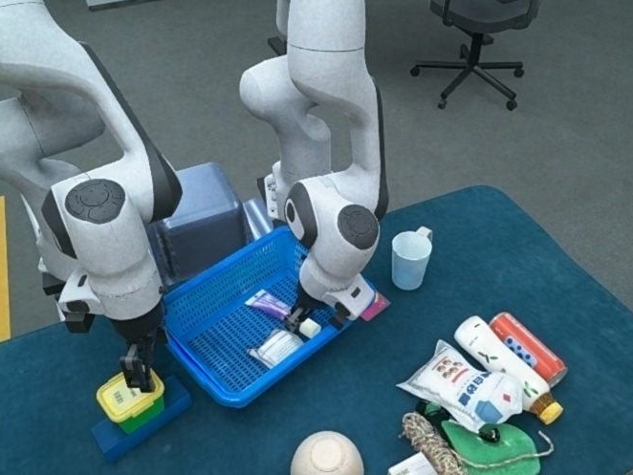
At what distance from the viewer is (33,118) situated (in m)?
0.98

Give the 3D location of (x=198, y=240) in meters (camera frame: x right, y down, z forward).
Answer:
(-0.278, 0.007, 1.378)

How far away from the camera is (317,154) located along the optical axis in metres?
1.21

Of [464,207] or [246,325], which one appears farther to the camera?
[464,207]

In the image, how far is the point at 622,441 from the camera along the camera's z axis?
3.164ft

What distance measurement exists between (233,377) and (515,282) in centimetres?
61.6

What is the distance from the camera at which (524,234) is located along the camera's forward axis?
1324mm

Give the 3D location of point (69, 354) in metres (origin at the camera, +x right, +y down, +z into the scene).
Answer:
(-0.466, 0.220, 1.109)

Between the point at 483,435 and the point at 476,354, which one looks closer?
the point at 483,435

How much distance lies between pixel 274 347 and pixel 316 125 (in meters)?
0.46

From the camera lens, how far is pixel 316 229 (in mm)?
894

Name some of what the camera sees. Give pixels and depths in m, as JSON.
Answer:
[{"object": "blue basket", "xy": [218, 391], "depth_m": 0.933}, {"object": "white sugar bag", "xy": [449, 372], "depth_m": 1.023}, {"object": "white bottle", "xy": [534, 389], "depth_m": 0.967}, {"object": "blue box", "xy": [119, 442], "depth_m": 0.939}]

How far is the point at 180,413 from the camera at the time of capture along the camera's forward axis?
101.6 centimetres

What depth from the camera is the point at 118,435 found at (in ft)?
3.11

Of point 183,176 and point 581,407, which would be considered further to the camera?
point 183,176

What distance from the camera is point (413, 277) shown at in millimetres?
1174

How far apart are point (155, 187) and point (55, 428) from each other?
0.50 metres

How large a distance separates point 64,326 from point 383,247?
2.232 feet
